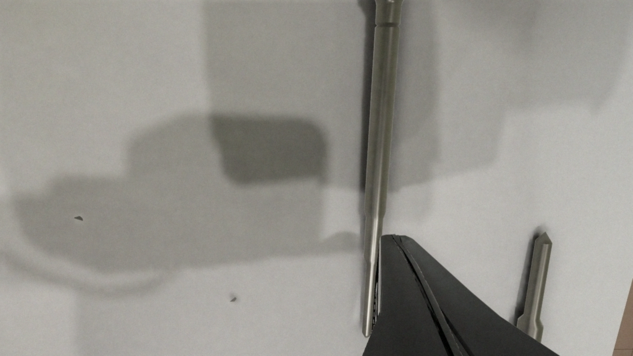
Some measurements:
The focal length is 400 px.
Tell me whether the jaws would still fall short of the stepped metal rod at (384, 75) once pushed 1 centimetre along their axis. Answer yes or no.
yes
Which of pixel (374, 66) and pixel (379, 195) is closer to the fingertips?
pixel (379, 195)
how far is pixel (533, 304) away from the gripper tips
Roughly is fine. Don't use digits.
six centimetres
